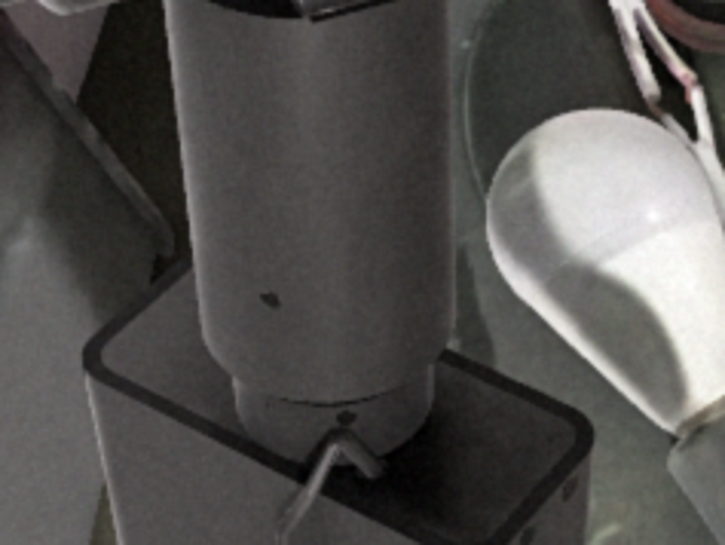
Point (469, 534) and point (32, 179): how much farther off is the second one (cm)?
102.0
depth check: the light bulb at (668, 301) beyond point (133, 537)? Return a boolean.
true
Estimate the distance between the camera and point (518, 215). (in cm)
68.7
Range to point (671, 218) (cm)?
68.0
